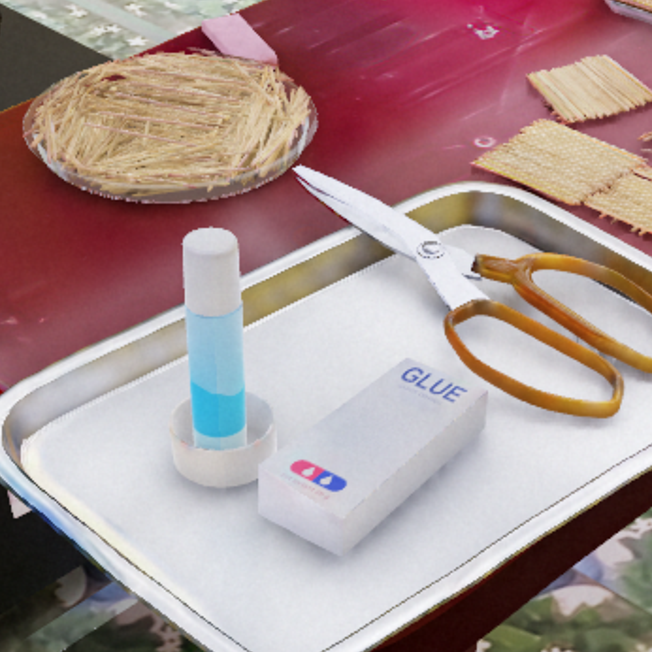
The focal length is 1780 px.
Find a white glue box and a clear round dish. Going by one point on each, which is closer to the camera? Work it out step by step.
White glue box: pixel (345, 481), depth ~ 70.3 cm
Clear round dish: pixel (217, 191), depth ~ 90.5 cm
Depths: 70.3 < 90.5
Closer: white glue box
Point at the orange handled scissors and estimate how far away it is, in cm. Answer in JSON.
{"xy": [458, 262], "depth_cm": 84.0}
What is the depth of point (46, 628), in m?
1.39
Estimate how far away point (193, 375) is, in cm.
70.9
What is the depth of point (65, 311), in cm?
83.2
